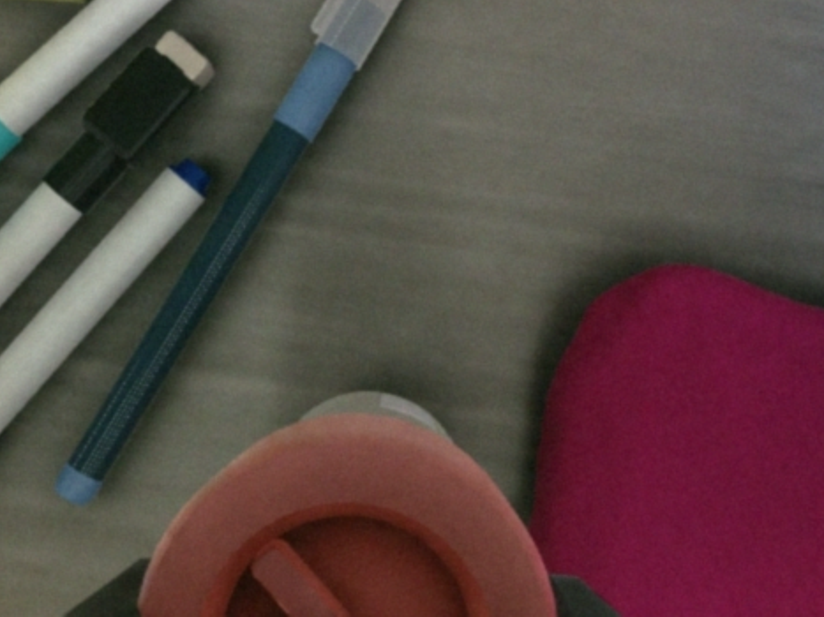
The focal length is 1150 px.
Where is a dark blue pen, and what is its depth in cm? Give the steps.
Pixel: (163, 328)
Edges: (67, 500), (338, 53)
Span in the image = sqrt((338 - 67)^2 + (500 - 53)^2) = 523 px
Actual span ≈ 10.4 cm
Depth = focal length * actual span / span in the image = 1150 * 10.4 / 523 = 22.9 cm
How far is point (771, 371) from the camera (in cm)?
21.2
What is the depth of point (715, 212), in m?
0.241
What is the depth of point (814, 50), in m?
0.243
